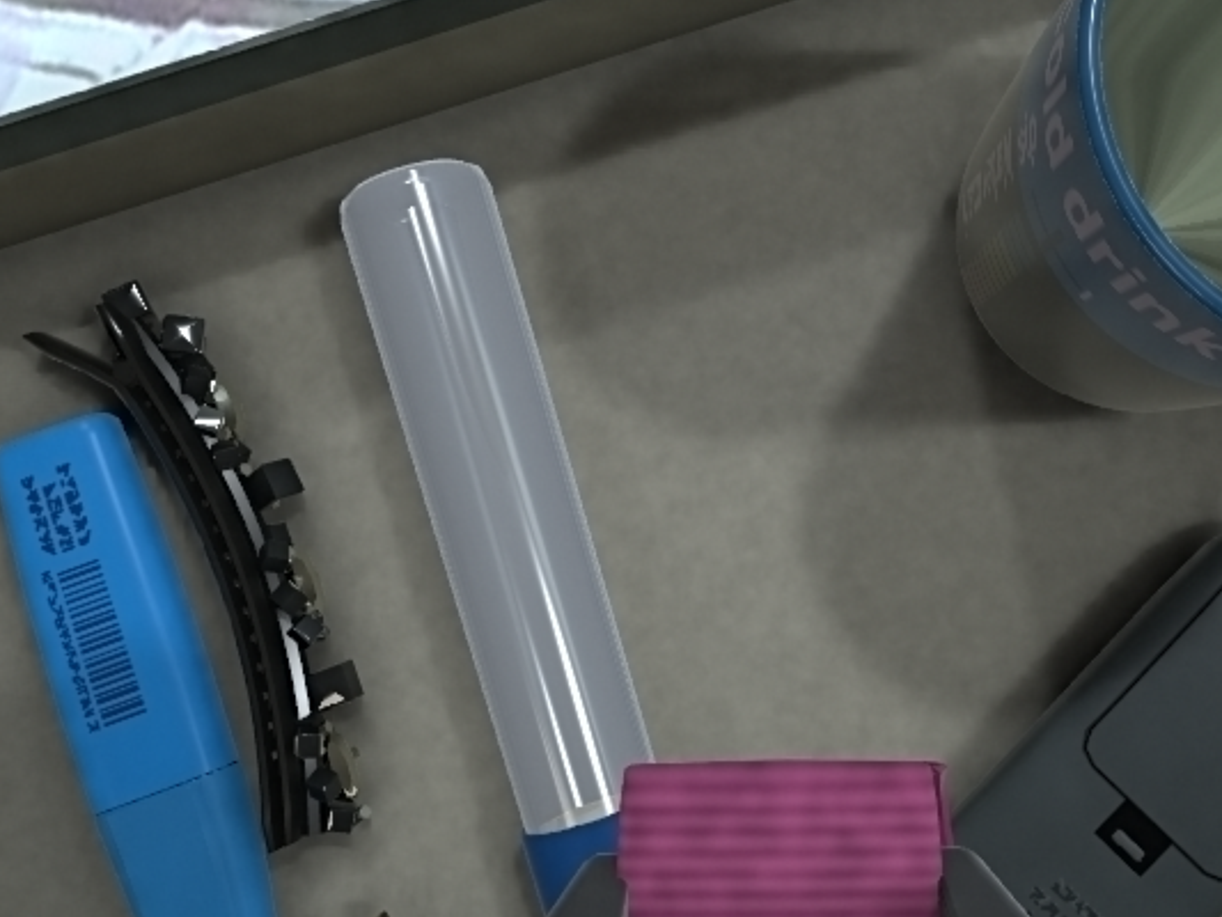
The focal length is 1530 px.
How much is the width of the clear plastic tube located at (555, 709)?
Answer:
2.5cm
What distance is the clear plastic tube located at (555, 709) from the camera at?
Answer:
24.5cm
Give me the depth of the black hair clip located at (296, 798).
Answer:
25.6cm
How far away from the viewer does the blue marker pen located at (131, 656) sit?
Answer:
25.6cm
